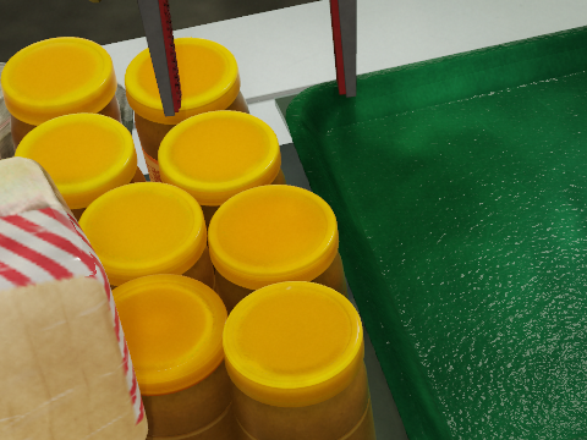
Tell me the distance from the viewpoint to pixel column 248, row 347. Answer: Around 0.590 m
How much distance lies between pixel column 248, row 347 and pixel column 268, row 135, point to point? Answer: Around 0.137 m
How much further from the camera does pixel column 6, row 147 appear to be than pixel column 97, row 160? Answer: Around 0.141 m
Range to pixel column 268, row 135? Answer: Around 0.691 m
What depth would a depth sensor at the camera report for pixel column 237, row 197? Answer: Around 0.661 m
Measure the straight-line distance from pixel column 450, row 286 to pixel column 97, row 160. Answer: Around 0.201 m
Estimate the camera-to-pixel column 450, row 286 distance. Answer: Around 0.760 m
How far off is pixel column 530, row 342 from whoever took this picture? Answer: Around 0.727 m
